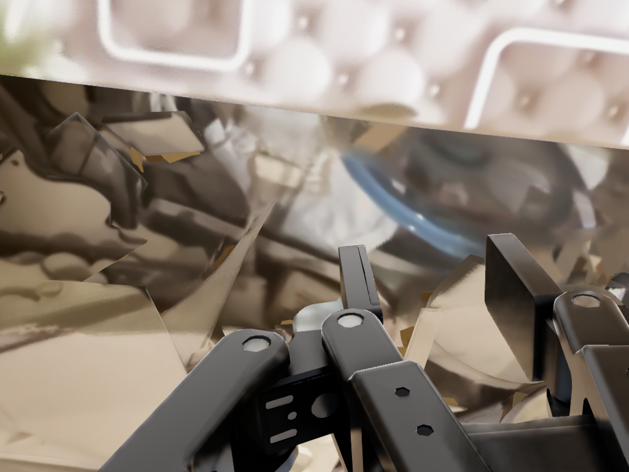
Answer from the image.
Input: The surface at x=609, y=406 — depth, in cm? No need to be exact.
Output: I'd say 9 centimeters.
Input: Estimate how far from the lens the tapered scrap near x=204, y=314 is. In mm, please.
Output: About 840 millimeters from the camera.
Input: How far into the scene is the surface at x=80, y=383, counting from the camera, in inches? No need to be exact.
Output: Close to 30 inches.
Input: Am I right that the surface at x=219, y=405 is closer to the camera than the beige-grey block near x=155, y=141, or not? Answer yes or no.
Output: yes
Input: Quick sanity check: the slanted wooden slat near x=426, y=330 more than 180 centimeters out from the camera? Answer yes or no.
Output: no
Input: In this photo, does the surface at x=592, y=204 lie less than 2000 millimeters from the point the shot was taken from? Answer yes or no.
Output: yes
